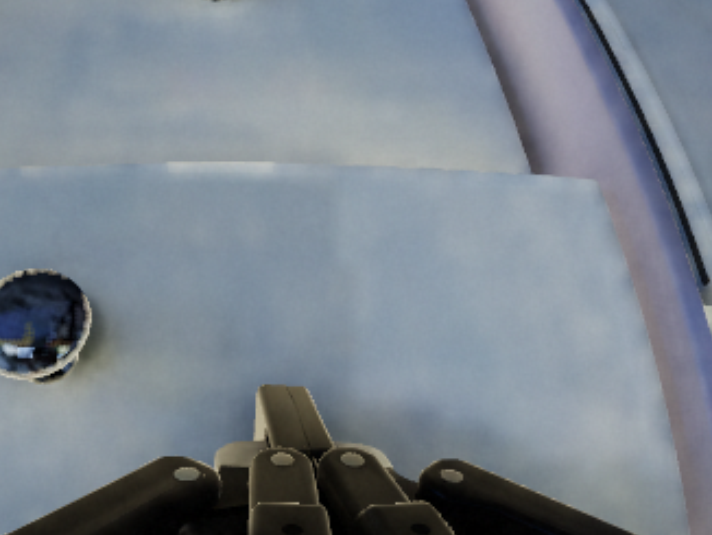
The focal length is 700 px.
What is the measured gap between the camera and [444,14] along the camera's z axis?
35.9cm

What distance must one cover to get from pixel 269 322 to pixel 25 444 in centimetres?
7.5

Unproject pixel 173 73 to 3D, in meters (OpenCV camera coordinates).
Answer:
(-0.080, -0.090, 0.303)

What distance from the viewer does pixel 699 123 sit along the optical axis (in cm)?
24.7

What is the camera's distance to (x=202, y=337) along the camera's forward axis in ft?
0.61

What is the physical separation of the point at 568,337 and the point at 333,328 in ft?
0.24

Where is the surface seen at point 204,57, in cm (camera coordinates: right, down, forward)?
(-6.7, -9.9, 31.1)

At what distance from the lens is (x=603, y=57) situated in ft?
0.90

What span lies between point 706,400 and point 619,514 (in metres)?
0.05

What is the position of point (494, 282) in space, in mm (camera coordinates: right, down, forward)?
(43, 4, 214)

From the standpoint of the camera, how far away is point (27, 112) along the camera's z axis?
278 mm

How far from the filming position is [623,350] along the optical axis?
209 millimetres

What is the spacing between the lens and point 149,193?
0.21 m

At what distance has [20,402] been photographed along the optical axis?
0.17 metres

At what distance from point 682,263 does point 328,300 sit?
0.12 metres

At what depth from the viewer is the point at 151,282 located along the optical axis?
0.19 m

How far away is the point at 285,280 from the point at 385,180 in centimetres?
5.3
